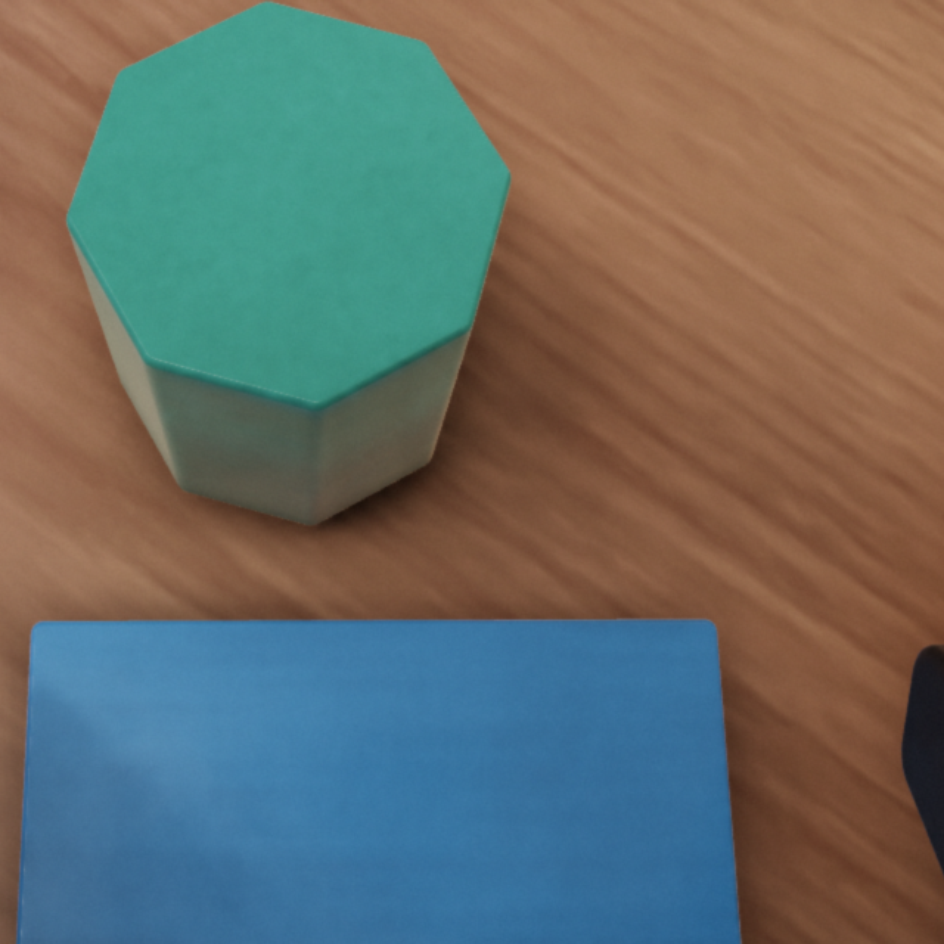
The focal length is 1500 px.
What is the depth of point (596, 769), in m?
0.125
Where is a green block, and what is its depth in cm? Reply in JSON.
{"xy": [300, 157], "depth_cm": 12.6}
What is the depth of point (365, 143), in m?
0.126
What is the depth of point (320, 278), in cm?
12.3
